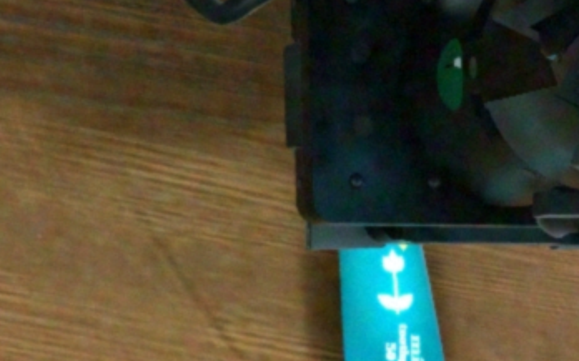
Question: How far is point <556, 182> from point <253, 115>, in centimeters? Digits only.
Answer: 16.9

Question: What's the depth to point <504, 87>, in centimeters? Digits only.
Answer: 102.1

Question: the depth at point <253, 115>, in centimeters? Digits only.
Answer: 119.4

Question: Is the gap between the camera and point <418, 70> smaller than 300 cm?
Answer: Yes.

Question: Compute the depth of point <321, 290> in camera coordinates. (in centimeters) Digits only.
Answer: 118.1

